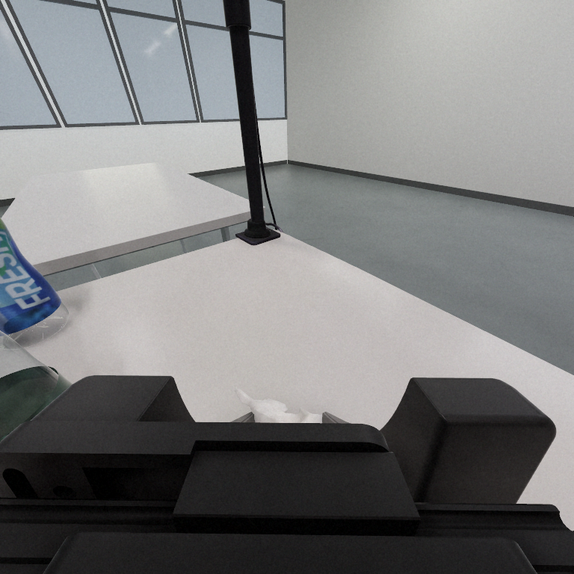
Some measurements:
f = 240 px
> Give me the depth of point <436, 346>. Give it in cm. Roughly is fine. Leave out the unit.
25
> Which has the larger depth value, point <391, 436> or the white table at <146, 207>?
white table at <146, 207>
> Of point <176, 378> and point <175, 312>, which sits deeper in the scene?
point <175, 312>
> 10 centimeters — is point <344, 369> closer than that to the camera?
Nope.
